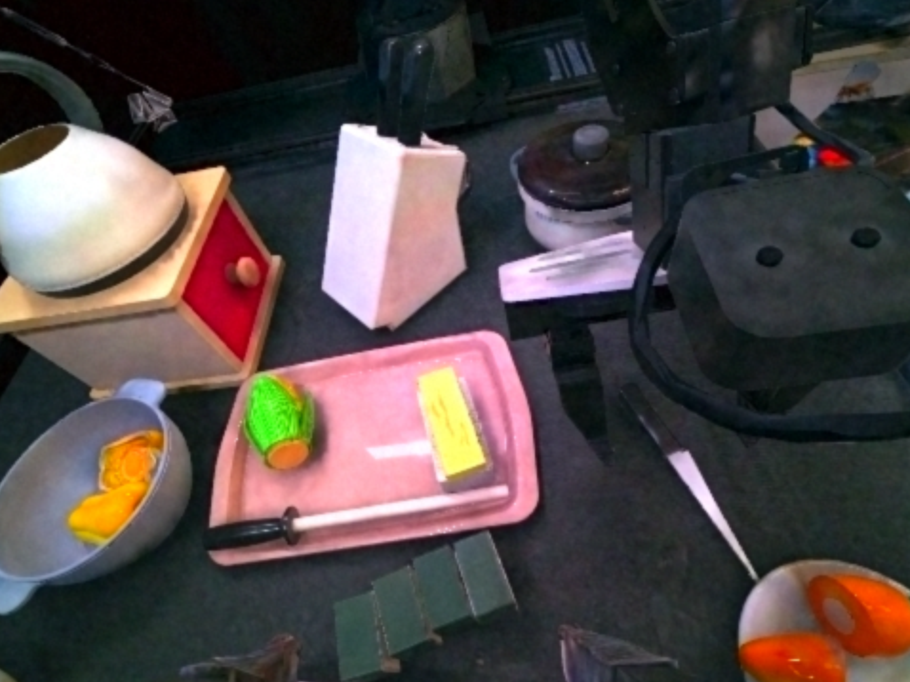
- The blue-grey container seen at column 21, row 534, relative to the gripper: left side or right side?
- The blue-grey container seen at column 21, row 534 is positioned to the gripper's left.
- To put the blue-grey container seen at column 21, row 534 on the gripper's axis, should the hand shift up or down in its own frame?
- In gripper coordinates, pointing straight at the blue-grey container seen at column 21, row 534 requires the gripper to move down.
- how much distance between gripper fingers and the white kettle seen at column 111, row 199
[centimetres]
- Straight-line range from the fingertips to the white kettle seen at column 111, row 199: 32.0 centimetres.
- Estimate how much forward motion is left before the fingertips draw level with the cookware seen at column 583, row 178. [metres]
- The axial distance from the jaws to the cookware seen at column 583, row 178 is 0.245 metres.
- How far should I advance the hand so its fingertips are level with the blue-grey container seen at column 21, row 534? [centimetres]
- Counting only the direction the gripper points, the blue-grey container seen at column 21, row 534 is ahead of the jaw tips by 18.4 centimetres.
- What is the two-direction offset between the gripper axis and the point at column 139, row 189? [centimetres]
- The alignment correction needed for the point at column 139, row 189 in gripper coordinates is 19.8 centimetres left and 17.6 centimetres up.
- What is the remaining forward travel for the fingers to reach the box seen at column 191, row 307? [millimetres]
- The along-axis distance from the fingertips to the box seen at column 191, row 307 works out to 218 millimetres.
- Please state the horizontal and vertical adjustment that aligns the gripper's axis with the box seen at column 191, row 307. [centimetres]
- In the gripper's own frame, pointing the fingers straight at the box seen at column 191, row 307 calls for a shift of 17.9 centimetres left and 10.0 centimetres up.
